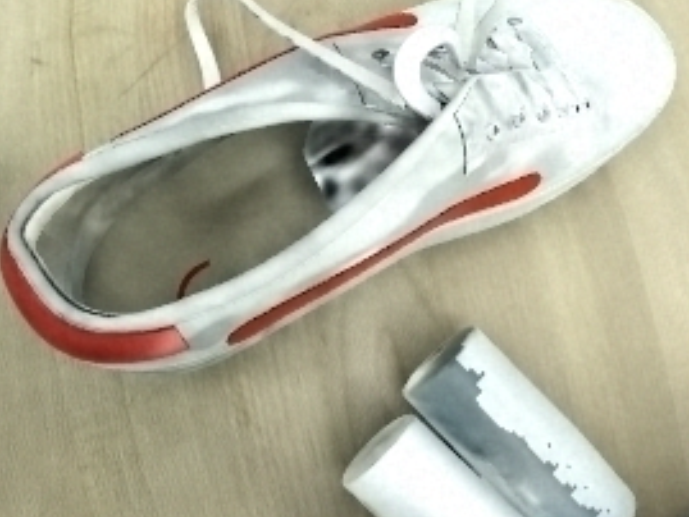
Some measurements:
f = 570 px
The direct distance between the spot at pixel (610, 39) and the white red shoe at pixel (154, 226) works out to 16.7 centimeters.
In camera coordinates, the white red shoe at pixel (154, 226) has a depth of 16.8 centimeters.
In terms of distance to the camera, between the spot at pixel (347, 3) and the spot at pixel (610, 39) the larger belongs to the spot at pixel (347, 3).
Looking through the camera, the spot at pixel (272, 467) is about 16.9 centimeters away.
The spot at pixel (188, 239) sits deeper in the scene than the spot at pixel (37, 303), by 6.4 centimeters.
